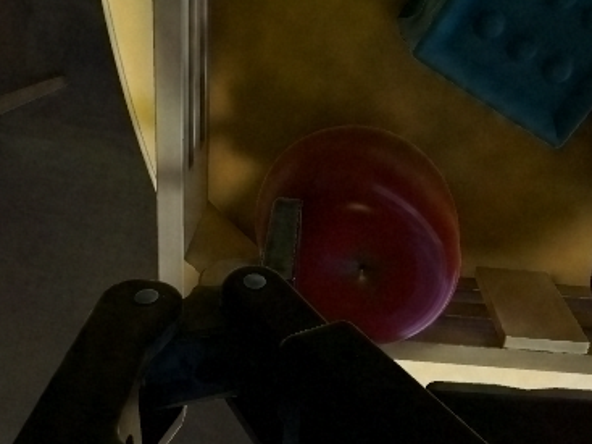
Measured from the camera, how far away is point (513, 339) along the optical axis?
23.1 cm

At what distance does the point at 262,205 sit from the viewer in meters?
0.216

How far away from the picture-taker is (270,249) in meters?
0.133

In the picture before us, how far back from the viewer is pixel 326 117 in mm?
248

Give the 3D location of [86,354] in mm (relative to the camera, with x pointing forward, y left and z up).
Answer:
(98, 31, -20)

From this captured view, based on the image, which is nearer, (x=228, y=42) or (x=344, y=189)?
(x=344, y=189)

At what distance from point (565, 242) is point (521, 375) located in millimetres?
74

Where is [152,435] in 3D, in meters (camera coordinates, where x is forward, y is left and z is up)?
(0.115, 0.025, -0.037)

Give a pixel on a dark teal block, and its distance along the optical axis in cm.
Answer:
(526, 18), 18.2 cm

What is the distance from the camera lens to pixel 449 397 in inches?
3.77

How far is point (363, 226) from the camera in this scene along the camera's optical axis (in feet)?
0.619

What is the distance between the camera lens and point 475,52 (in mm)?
186

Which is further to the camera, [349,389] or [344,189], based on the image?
[344,189]

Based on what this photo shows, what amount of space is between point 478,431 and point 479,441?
0.011 metres

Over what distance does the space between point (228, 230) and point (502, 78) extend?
124 mm

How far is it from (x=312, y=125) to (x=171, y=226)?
2.76 inches

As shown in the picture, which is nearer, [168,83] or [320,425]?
[320,425]

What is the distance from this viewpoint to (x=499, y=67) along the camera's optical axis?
18.7cm
